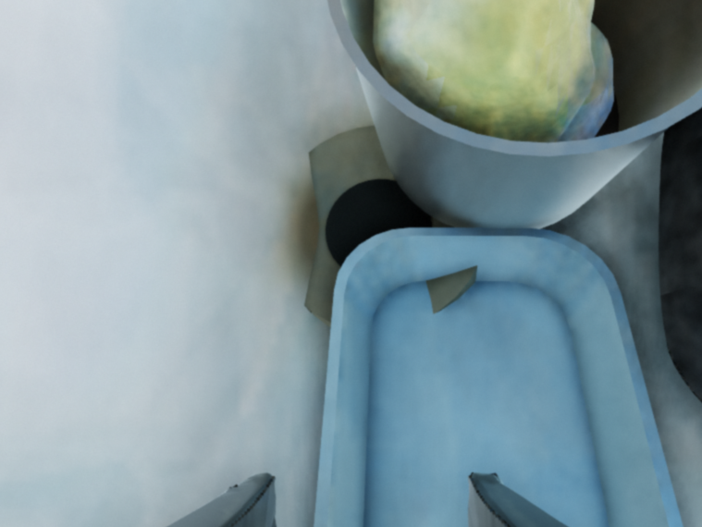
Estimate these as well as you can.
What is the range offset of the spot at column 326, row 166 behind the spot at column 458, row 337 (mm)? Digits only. 28
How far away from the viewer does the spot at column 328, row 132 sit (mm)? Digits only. 175
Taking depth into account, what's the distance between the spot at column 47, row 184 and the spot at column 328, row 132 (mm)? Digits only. 92
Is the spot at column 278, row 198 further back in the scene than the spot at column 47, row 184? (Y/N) Y
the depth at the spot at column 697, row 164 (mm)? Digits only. 107
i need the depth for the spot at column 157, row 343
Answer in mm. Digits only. 122
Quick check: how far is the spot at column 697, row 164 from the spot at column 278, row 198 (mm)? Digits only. 117
